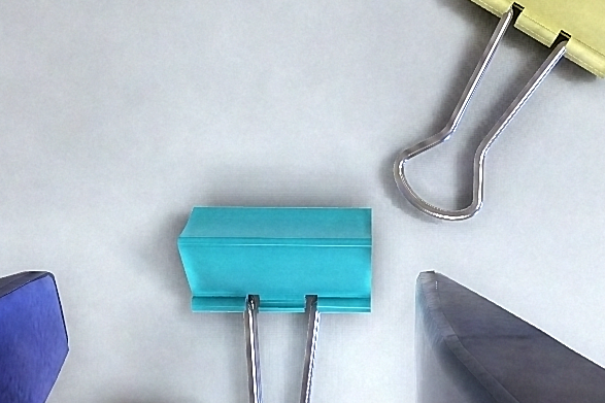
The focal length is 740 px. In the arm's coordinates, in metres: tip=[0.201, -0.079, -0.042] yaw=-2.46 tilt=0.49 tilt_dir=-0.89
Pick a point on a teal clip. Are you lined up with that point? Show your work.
Teal clip: at (271, 268)
Going straight down, the gripper lands at: (278, 320)
Error right in the image ≈ 0.001 m
Error up in the image ≈ 0.007 m
Image right, in the arm's axes = (cos(yaw), sin(yaw)) = (cos(-2.46), sin(-2.46)) = (-0.777, -0.630)
Image up, in the arm's axes = (-sin(yaw), cos(yaw)) = (0.630, -0.777)
Move = error right * image right + error up * image up = 0.001 * (-0.777, -0.630) + 0.007 * (0.630, -0.777) = (0.004, -0.006) m
Goal = tip + move = (0.201, -0.079) + (0.004, -0.006) = (0.205, -0.085) m
Length of the move = sqrt(0.004^2 + (-0.006)^2) = 0.007 m
Lined up (within 0.02 m)? 0.007 < 0.02, so yes
